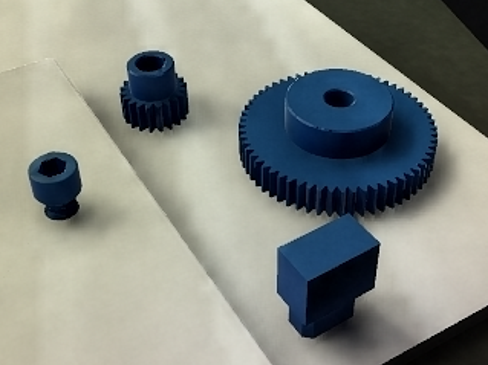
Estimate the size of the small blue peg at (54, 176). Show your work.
Actual size: about 1.8 cm
Opposite edges: (48, 152), (65, 219)
Size in pixels = sqrt((65 - 48)^2 + (219 - 152)^2) = 69 px
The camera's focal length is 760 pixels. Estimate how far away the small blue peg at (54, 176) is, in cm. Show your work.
Distance = focal length * actual size / size in pixels = 760 * 1.8 / 69 = 19.8 cm
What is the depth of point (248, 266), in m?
0.208
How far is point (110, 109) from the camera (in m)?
0.264
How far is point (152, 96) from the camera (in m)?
0.249
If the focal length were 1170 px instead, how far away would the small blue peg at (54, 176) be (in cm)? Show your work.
Distance = focal length * actual size / size in pixels = 1170 * 1.8 / 69 = 30.5 cm
